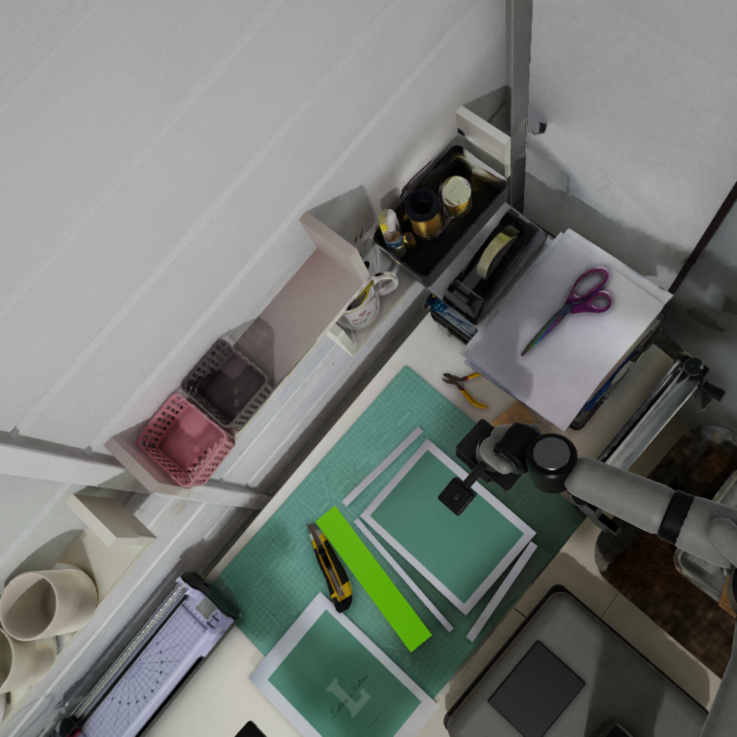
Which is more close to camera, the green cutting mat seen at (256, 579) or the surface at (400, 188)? It's the surface at (400, 188).
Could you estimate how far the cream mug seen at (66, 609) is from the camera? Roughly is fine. That's 94 centimetres.
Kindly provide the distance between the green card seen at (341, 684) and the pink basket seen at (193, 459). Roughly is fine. Somewhere around 59 centimetres.
